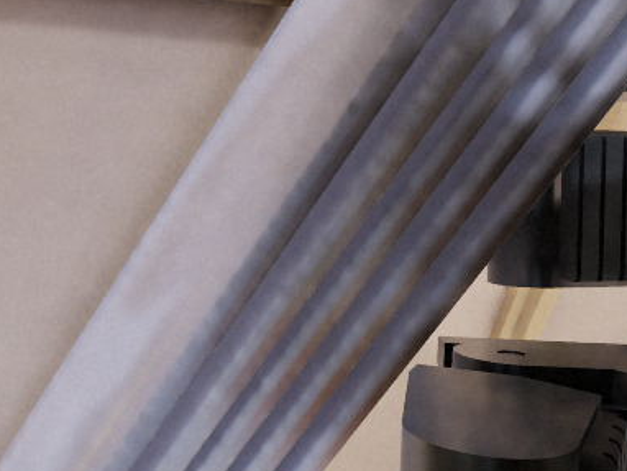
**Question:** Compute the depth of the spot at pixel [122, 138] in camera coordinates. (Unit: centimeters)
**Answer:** ~21 cm.

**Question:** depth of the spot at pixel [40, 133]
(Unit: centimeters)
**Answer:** ~20 cm.

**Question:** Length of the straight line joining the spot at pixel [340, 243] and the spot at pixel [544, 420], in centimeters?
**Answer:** ~3 cm.

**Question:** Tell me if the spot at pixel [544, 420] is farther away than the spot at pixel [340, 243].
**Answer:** No.

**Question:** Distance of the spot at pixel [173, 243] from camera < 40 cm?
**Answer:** Yes.

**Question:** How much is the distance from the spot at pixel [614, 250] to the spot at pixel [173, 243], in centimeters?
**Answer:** ~9 cm.

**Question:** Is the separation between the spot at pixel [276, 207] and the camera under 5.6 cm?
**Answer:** No.

